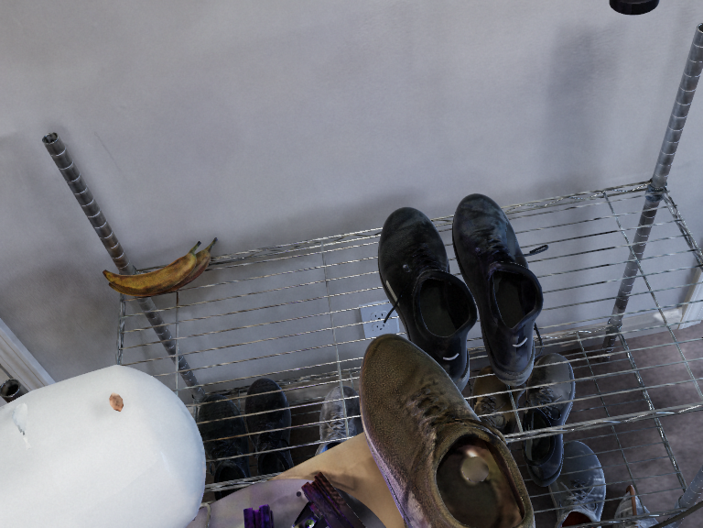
Of the yellow brown banana at (x=143, y=285) and the brown shoe at (x=424, y=423), the lower depth value goes to the brown shoe.
Straight-line distance, the brown shoe at (x=424, y=423) to the metal wire shelf rack at (x=691, y=78): 66.6 cm.
The nearer to the camera, of the black shoe at (x=411, y=285) and pixel (x=356, y=505), is pixel (x=356, y=505).
The z-distance from the camera to the metal wire shelf rack at (x=691, y=78) is 105.5 cm.
